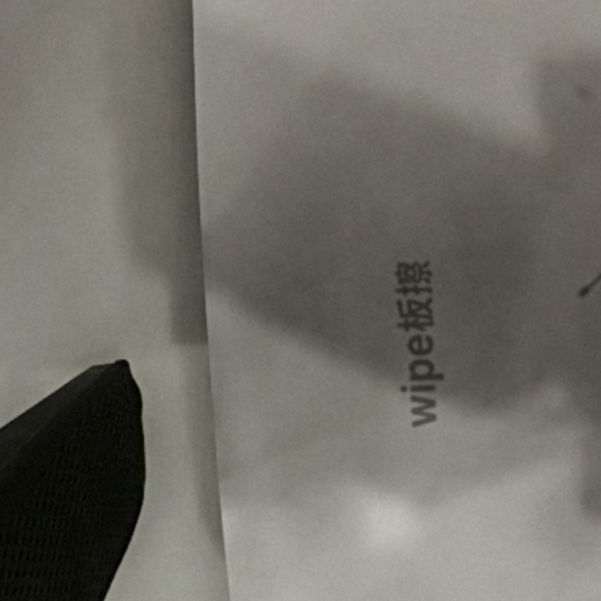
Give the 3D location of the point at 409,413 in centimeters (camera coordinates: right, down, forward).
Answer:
(1.5, 1.5, 11.2)

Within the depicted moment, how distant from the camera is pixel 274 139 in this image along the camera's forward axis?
11.0 centimetres

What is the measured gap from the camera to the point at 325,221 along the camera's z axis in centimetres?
10.9

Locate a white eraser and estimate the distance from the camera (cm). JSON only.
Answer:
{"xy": [457, 55], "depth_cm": 10.3}

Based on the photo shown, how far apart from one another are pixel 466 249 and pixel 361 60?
3.0 centimetres

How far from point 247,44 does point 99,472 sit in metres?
0.061

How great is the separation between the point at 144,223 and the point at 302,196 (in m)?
0.045

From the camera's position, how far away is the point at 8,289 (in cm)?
15.2

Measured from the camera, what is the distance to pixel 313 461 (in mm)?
117

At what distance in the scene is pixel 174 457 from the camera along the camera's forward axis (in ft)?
0.504

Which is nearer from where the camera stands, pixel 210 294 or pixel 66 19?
pixel 210 294

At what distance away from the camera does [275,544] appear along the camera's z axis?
0.401ft

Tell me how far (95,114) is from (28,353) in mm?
45

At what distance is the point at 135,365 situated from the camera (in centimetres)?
15.1

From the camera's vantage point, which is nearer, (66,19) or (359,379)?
(359,379)

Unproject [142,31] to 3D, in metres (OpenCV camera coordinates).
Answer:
(-0.027, -0.047, 0.138)

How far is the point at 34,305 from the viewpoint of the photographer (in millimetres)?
152
